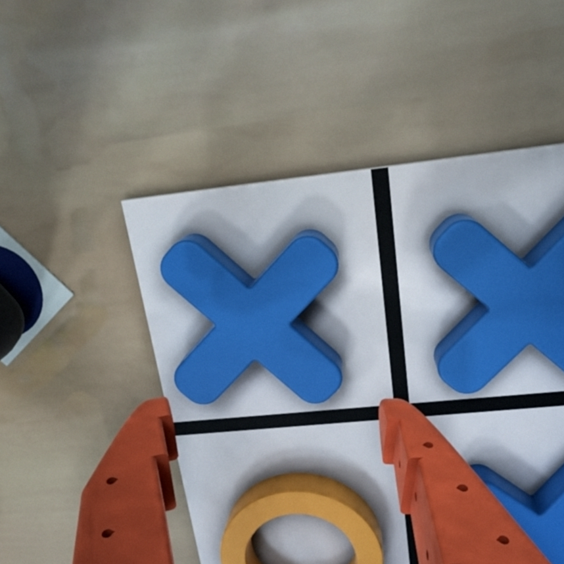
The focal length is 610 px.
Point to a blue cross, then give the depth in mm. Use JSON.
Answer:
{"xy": [244, 308], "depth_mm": 136}

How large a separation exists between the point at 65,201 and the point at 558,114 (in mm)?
112

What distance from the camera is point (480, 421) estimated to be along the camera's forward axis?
0.147m

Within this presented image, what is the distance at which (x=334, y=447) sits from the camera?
0.153 metres

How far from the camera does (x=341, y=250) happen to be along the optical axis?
139 millimetres

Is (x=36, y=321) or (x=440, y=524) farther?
(x=36, y=321)

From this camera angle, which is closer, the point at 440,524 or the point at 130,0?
the point at 440,524

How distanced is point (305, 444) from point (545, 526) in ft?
0.198

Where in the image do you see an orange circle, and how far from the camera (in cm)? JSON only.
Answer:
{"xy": [240, 528], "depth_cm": 15.3}

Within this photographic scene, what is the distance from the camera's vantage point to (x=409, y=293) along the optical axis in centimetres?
14.0

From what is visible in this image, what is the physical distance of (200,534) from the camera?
165mm

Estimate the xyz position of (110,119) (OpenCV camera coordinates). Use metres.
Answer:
(-0.039, -0.036, 0.139)

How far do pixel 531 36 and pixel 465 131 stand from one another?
2.2 centimetres

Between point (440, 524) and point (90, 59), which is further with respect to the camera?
point (90, 59)

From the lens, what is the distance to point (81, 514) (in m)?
0.090

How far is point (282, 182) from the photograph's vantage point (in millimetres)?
136

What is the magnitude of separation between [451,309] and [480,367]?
0.015 metres

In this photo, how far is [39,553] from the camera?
17.6cm

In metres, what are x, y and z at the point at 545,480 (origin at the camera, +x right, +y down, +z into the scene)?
(0.066, 0.050, 0.150)
